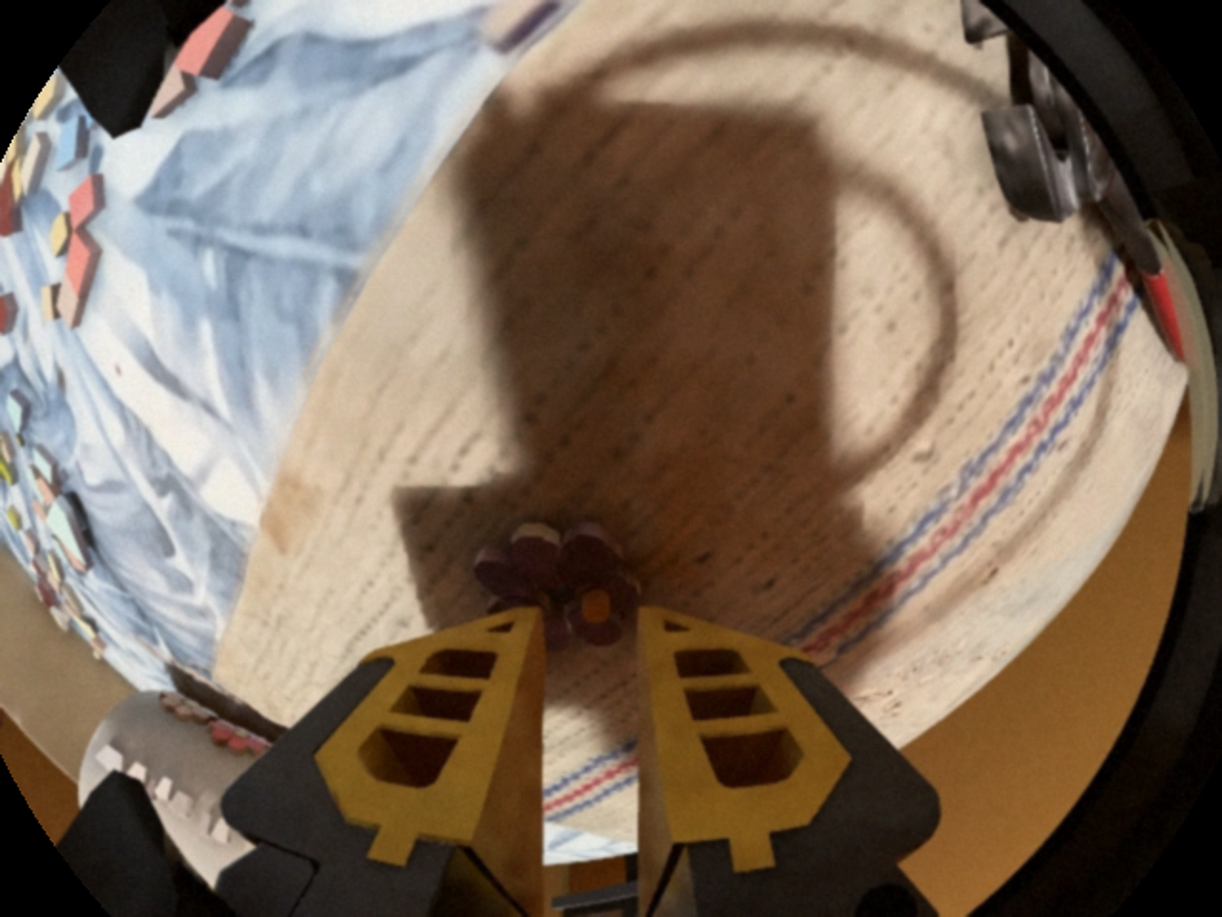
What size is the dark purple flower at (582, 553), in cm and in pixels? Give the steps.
True span ≈ 1.4 cm
Opposite edges: (555, 567), (613, 538)
Apparent span = √((613 - 555)² + (567 - 538)²) = 65 px
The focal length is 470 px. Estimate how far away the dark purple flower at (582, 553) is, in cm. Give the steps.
Depth = focal length × true span / apparent span = 470 × 1.4 / 65 = 10.1 cm
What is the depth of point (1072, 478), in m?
0.096
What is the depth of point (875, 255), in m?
0.072
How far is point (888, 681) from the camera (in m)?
0.131
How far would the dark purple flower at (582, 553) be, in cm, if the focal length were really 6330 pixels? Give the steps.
Depth = focal length × true span / apparent span = 6330 × 1.4 / 65 = 136.3 cm
